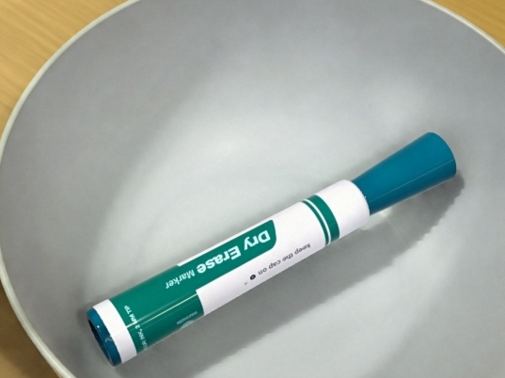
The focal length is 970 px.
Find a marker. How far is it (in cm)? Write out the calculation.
Location: (158, 310)
Edges: (96, 340), (366, 203)
Size in pixels = √((366 − 96)² + (340 − 203)²) = 303 px
True size ≈ 9.6 cm
Depth = focal length × true size / size in pixels = 970 × 9.6 / 303 = 30.7 cm
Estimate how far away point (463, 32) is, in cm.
31.0
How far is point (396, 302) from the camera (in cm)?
32.4
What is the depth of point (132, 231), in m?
0.337
